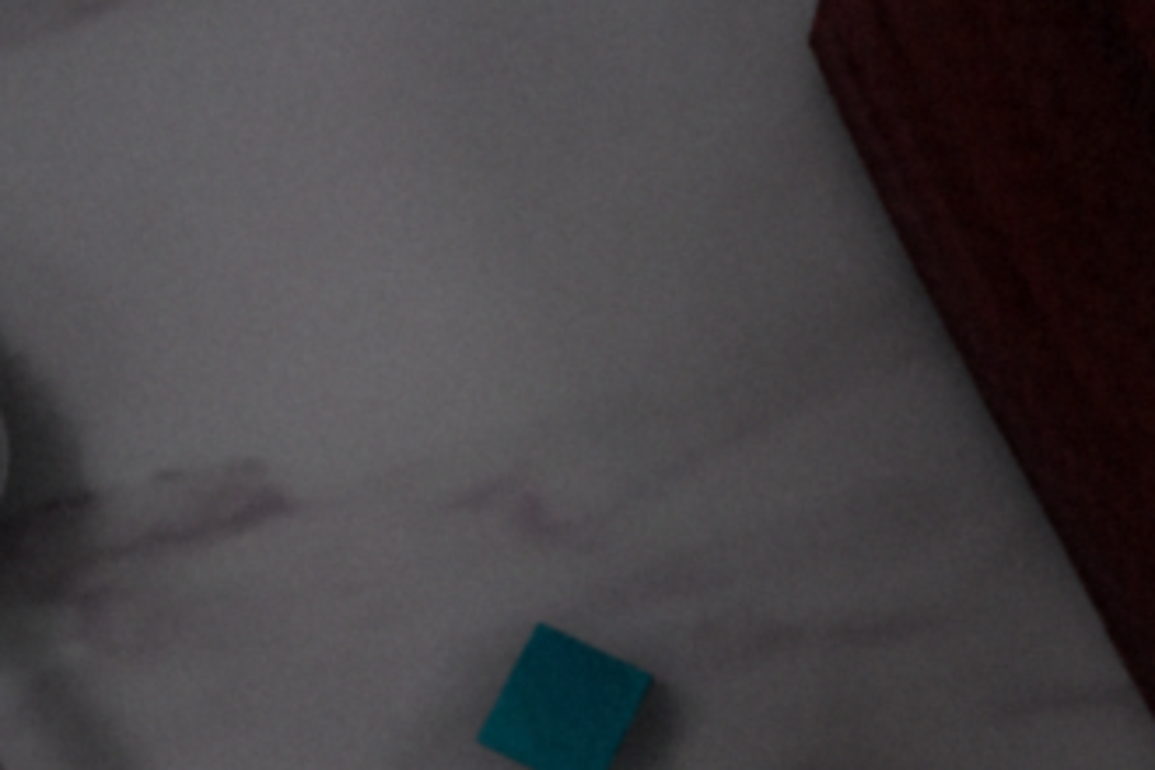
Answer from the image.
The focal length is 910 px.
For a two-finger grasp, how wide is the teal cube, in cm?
around 3.9 cm

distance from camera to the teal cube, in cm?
around 26.8 cm

